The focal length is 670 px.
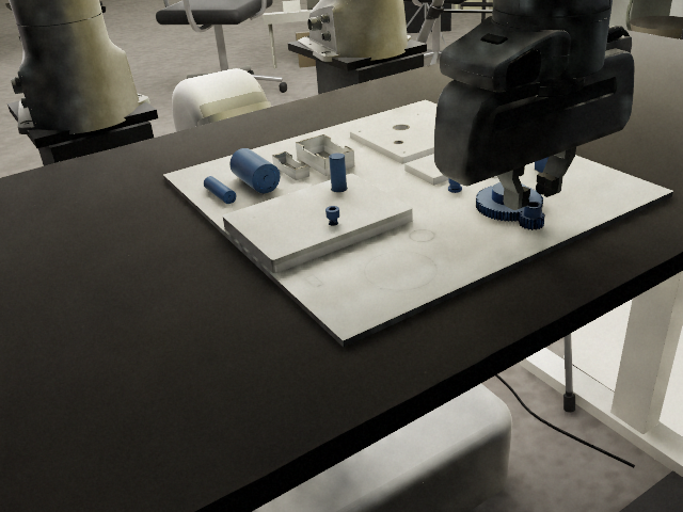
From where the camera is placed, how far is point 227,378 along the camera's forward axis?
1.537 ft

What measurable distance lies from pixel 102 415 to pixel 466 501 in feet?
3.180

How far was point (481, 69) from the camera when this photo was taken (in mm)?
478

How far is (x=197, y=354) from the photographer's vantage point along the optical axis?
49.3 centimetres

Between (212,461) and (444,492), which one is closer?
(212,461)

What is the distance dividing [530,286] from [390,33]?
716 mm

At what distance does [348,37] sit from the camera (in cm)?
112.5

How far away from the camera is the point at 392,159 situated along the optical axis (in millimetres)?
763

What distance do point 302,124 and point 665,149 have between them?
44.8 cm

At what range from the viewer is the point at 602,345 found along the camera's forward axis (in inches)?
59.14

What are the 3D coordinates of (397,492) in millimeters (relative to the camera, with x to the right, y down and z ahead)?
(95, 400, 1129)

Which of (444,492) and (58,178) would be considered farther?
(444,492)

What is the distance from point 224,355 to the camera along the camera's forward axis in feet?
1.607

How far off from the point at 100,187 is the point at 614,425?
1159mm

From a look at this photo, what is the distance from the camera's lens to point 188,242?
640 millimetres

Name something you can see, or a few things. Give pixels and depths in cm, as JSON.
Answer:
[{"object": "light stand", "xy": [571, 403], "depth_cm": 146.1}, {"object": "small blue gear", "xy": [536, 222], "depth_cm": 60.0}, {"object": "thick blue cylinder", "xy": [269, 179], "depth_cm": 70.3}]

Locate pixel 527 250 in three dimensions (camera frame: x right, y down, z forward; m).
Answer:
(0.160, -0.005, 0.576)

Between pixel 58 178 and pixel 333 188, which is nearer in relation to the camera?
pixel 333 188
